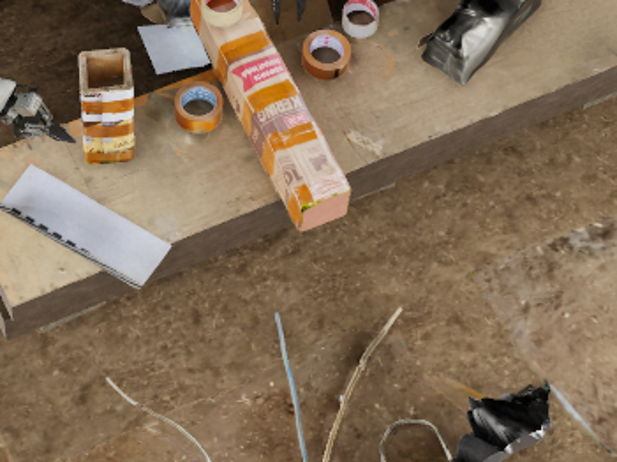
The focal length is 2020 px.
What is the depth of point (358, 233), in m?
4.522
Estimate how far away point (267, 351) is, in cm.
434.8
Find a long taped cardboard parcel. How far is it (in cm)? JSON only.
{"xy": [289, 136], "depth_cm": 422.5}
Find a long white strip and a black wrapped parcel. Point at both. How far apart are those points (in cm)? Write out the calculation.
Long white strip: pixel (39, 191), depth ≈ 422.0 cm
Black wrapped parcel: pixel (459, 34), depth ≈ 441.4 cm
Gap across the image ≈ 94.6 cm
Depth gap = 441.4 − 422.0 = 19.4 cm
Straight-line distance = √(gap across the image² + depth gap²) = √(94.6² + 19.4²) = 96.6 cm
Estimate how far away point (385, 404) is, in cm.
429.0
